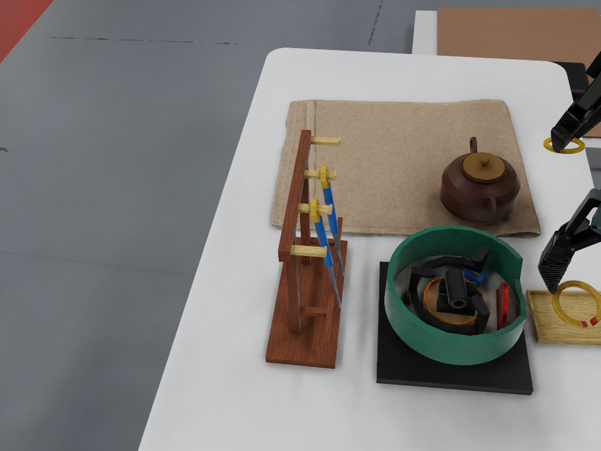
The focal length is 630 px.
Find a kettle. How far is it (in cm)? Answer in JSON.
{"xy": [489, 182], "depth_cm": 91.1}
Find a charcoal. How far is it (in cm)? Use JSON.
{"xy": [451, 276], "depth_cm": 77.5}
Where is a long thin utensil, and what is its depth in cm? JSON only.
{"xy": [333, 220], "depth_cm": 78.6}
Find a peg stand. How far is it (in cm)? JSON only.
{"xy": [304, 273], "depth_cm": 89.5}
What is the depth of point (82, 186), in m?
2.218
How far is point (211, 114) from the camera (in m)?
2.463
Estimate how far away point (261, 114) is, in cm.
116.8
